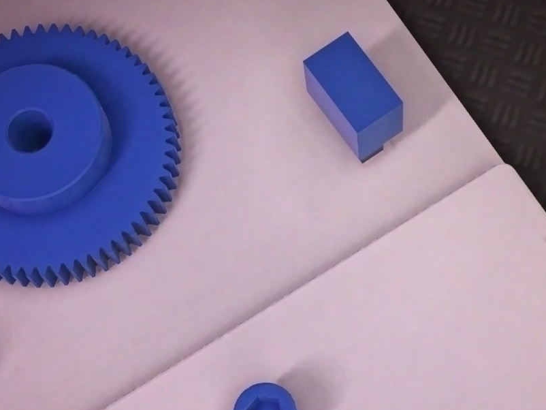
The blue block seen at (339, 66) is less than 0.5 m from camera, true? Yes or no?

Yes

From the camera, how far is point (431, 216)?

0.313 m

Find the distance between point (480, 185) and the camera.

0.315 m

How far away from the viewer does point (194, 197) sit?

0.335 m

